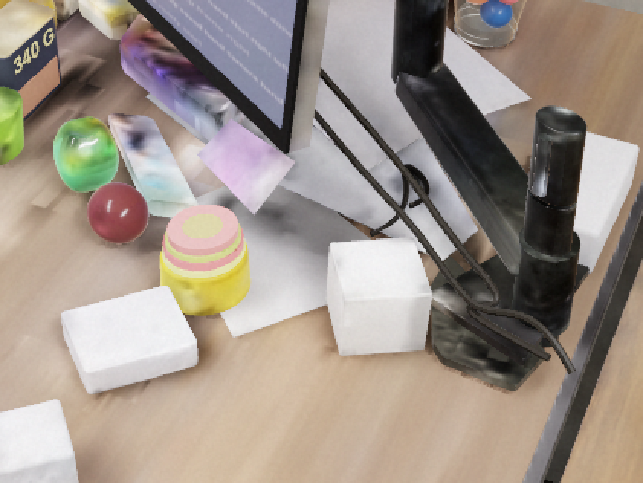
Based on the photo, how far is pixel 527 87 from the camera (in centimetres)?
131.2

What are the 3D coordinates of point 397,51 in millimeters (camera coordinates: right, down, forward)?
(67, -168, 1111)

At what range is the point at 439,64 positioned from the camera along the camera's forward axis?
3.657 ft

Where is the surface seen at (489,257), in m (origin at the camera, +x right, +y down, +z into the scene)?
(0.146, 0.014, 1.111)

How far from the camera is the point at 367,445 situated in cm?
94.8

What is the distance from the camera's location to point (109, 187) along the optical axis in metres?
1.085

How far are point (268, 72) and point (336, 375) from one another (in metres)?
0.247

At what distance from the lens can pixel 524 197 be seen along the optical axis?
1022 mm

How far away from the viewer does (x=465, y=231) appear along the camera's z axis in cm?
112.4

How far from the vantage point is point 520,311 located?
101.8 cm

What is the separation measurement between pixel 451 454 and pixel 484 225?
19.4cm

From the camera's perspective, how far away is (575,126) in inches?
35.99

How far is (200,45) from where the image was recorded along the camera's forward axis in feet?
3.582

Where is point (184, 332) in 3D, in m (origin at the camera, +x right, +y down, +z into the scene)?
(-0.109, 0.072, 0.990)
